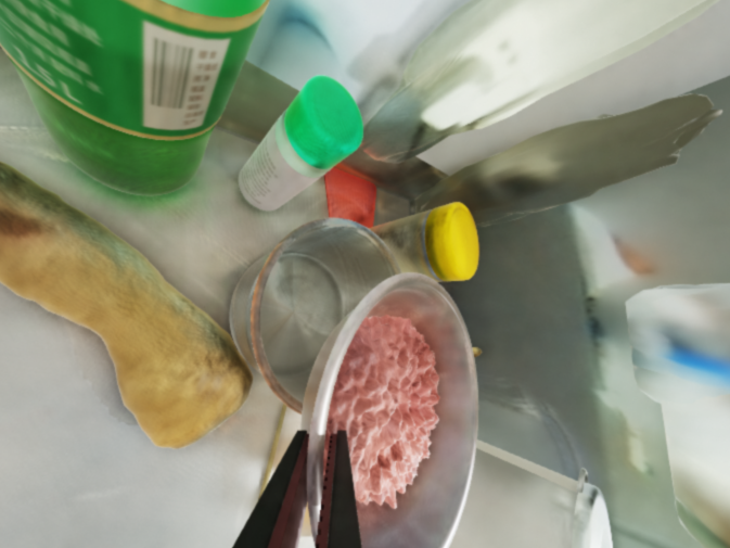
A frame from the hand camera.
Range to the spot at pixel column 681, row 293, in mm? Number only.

264

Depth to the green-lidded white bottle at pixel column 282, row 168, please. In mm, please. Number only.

215

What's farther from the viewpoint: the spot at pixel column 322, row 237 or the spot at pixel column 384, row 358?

spot at pixel column 322, row 237

